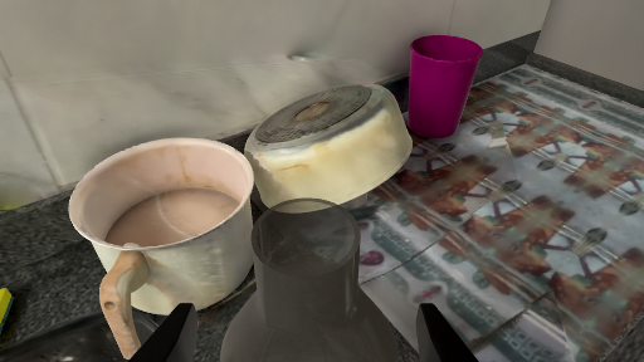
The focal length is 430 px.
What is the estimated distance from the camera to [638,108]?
2.491 ft

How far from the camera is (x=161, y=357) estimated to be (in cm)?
10.7

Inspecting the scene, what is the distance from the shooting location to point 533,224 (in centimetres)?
53.1

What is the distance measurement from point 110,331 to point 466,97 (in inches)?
22.09

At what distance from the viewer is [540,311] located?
434 millimetres

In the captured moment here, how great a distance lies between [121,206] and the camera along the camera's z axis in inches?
18.71

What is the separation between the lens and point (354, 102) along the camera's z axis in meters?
0.476

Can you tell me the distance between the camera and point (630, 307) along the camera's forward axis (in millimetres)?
437

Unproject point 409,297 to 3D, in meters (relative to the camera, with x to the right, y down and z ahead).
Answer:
(0.089, 0.118, 0.438)

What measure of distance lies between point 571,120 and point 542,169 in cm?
17.3

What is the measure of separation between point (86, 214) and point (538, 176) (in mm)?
565

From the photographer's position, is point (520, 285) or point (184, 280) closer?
point (184, 280)

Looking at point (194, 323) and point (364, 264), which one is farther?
point (364, 264)

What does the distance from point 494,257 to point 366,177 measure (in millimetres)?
180

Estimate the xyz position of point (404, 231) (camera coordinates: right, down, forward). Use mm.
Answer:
(99, 61, 521)

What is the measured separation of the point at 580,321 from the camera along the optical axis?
0.425 meters

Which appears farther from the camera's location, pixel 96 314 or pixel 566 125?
pixel 566 125
